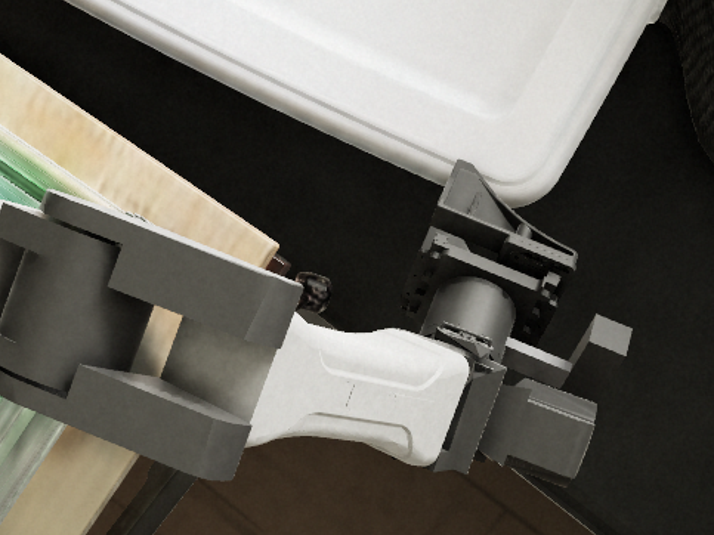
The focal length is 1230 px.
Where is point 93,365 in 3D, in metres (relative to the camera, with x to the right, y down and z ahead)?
(-0.113, 0.042, 0.524)

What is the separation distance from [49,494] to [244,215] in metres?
0.361

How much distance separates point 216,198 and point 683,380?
1.416 ft

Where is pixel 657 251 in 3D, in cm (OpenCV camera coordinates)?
(25.6, -1.3, 105.9)

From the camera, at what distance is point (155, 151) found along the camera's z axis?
1.081m

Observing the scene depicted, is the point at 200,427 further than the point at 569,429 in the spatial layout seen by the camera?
No

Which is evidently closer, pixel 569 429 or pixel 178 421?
pixel 178 421

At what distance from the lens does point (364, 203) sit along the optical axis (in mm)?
1072

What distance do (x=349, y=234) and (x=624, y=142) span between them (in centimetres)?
24.8

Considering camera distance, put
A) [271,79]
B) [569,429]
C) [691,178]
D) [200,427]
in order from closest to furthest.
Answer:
[200,427]
[569,429]
[271,79]
[691,178]

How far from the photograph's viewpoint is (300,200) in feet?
3.524

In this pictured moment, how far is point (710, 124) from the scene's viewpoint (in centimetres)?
100.0

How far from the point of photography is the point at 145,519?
76.6cm

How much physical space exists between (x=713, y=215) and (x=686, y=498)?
0.243 metres

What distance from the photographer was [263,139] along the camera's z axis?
1.076 meters

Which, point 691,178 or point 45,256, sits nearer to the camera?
point 45,256

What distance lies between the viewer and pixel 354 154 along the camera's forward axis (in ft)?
3.518

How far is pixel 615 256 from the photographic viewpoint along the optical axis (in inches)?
41.77

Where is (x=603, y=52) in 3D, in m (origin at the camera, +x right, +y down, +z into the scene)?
(0.182, -0.159, 0.917)

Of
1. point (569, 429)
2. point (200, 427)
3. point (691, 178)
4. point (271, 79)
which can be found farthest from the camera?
point (691, 178)

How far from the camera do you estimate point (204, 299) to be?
1.671 ft

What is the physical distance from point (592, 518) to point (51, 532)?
19.24 inches

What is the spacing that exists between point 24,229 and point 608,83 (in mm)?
529
